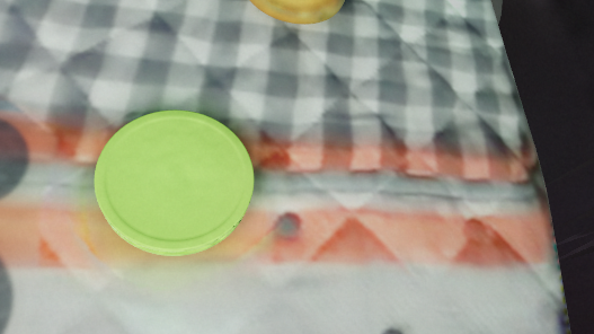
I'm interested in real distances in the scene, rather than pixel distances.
range pixel [247, 252] to pixel [349, 106]: 6.3 cm
camera depth of pixel [285, 191]: 15.2 cm
pixel [458, 42] to pixel [247, 252] depth separation: 4.9 cm
pixel [227, 302] depth estimate: 13.6 cm
pixel [450, 301] distance to camera: 14.8 cm
